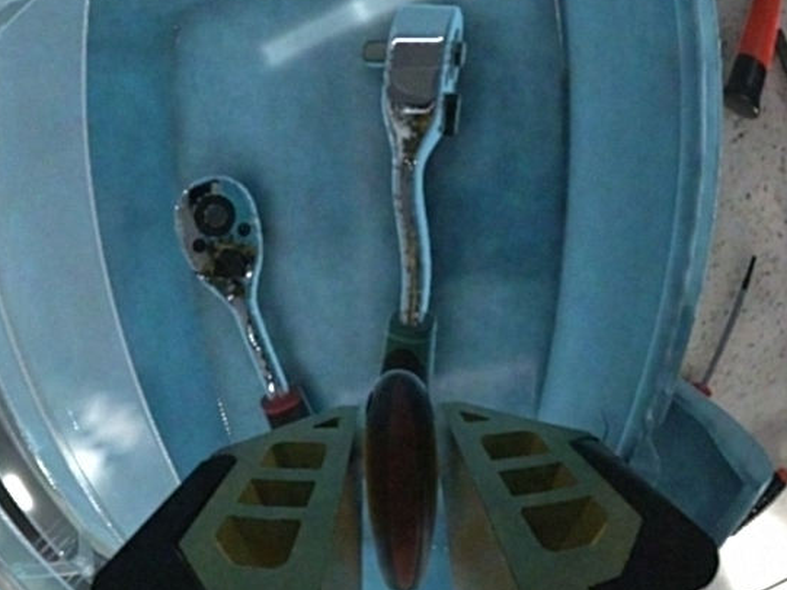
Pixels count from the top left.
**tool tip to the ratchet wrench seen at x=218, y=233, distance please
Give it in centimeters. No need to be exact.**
About 8 cm straight-line.

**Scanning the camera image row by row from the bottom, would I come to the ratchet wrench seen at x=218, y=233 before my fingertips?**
No.

